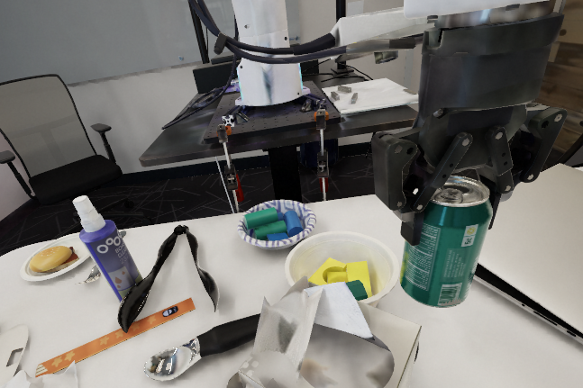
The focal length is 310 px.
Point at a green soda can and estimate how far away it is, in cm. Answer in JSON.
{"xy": [460, 222], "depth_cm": 25.0}
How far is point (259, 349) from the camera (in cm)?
25.8
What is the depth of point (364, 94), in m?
0.796
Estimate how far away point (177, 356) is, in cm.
40.2
